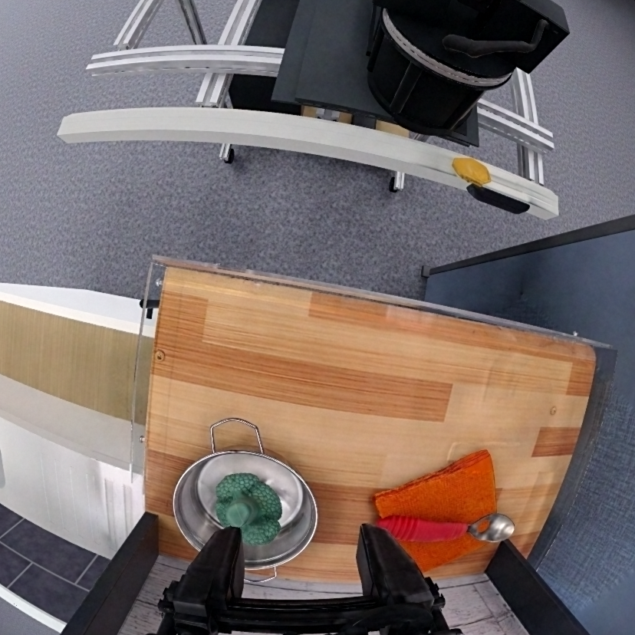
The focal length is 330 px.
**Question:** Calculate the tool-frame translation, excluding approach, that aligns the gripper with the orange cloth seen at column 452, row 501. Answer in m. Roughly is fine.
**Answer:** The alignment correction needed for the orange cloth seen at column 452, row 501 in the end effector's frame is 0.13 metres right and 0.05 metres down.

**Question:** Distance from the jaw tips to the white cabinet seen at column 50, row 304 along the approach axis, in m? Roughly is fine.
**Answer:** 0.22 metres forward.

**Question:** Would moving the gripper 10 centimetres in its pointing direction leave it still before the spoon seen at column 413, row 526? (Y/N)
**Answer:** N

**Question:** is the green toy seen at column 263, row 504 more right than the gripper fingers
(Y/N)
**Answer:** N

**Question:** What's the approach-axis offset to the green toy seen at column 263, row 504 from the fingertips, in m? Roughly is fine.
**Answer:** Still 0.08 metres.

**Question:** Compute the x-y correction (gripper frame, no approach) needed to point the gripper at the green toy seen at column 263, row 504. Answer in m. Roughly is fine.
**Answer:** Move the gripper 0.02 metres left and 0.03 metres down.

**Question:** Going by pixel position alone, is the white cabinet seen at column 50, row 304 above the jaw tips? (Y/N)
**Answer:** Y.

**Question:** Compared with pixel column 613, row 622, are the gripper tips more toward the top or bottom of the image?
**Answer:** The gripper tips are closer to the top edge than pixel column 613, row 622.

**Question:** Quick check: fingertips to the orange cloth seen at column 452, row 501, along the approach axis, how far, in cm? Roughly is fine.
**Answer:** About 9 centimetres along the axis.

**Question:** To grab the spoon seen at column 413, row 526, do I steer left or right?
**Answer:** Right, that's it.

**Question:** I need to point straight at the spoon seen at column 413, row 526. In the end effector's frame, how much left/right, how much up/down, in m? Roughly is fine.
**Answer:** Move 0.09 metres right and 0.06 metres down.

